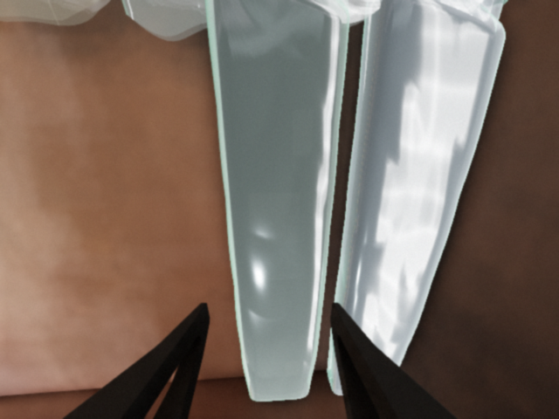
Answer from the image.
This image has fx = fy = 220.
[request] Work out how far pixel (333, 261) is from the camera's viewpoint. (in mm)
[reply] 159 millimeters.
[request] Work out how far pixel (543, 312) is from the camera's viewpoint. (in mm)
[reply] 86 millimeters.
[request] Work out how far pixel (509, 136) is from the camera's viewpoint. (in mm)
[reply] 97 millimeters.
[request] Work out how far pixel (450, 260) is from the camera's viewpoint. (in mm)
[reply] 129 millimeters.
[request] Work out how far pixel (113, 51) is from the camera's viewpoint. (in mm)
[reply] 104 millimeters.
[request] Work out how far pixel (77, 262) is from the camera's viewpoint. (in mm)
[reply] 147 millimeters.
